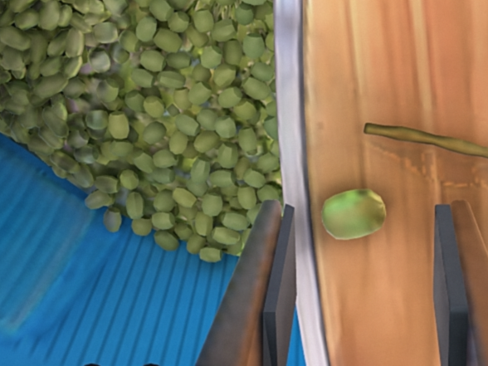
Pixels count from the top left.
how far from the twig near 373,129 are the gripper tips right now 2.5 cm
Forward distance along the approach axis, fingertips to pixel 194,304? 28.5 cm
fingertips to pixel 119,148 under 80 cm? yes
Say the move that gets the fingers lined up with pixel 194,304. left by 9.3 cm / down by 17.3 cm
